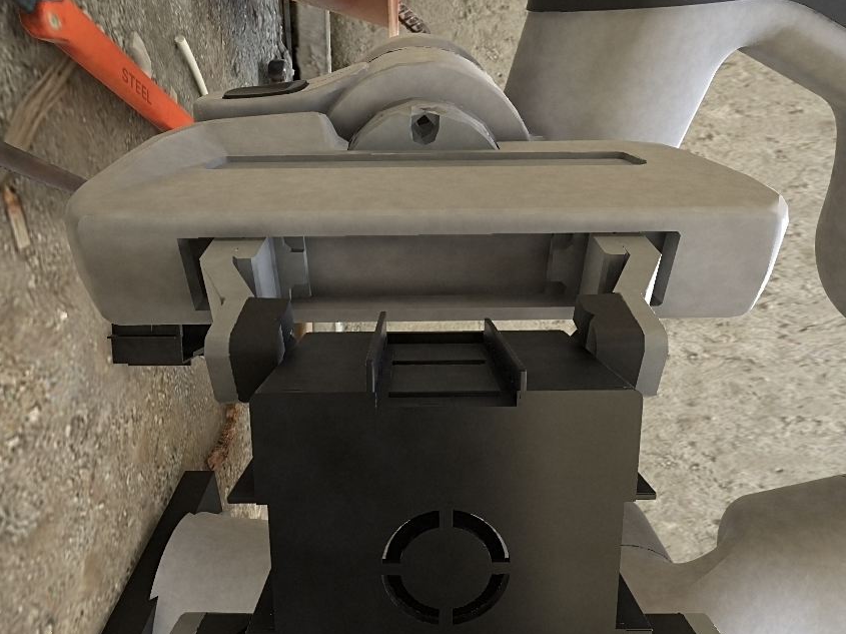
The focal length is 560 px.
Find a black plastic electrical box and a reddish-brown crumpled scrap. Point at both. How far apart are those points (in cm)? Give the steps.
Black plastic electrical box: at (558, 596), depth ≈ 9.8 cm
Reddish-brown crumpled scrap: at (224, 436), depth ≈ 57.4 cm
Offset across the image ≈ 23.1 cm
Depth offset = 57.4 - 9.8 = 47.6 cm
Total distance = √(offset across the image² + depth offset²) = √(23.1² + 47.6²) = 52.9 cm
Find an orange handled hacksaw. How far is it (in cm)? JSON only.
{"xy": [63, 16], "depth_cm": 28.5}
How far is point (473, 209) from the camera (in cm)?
14.7
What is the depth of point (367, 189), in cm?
15.8
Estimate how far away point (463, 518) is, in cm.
9.6
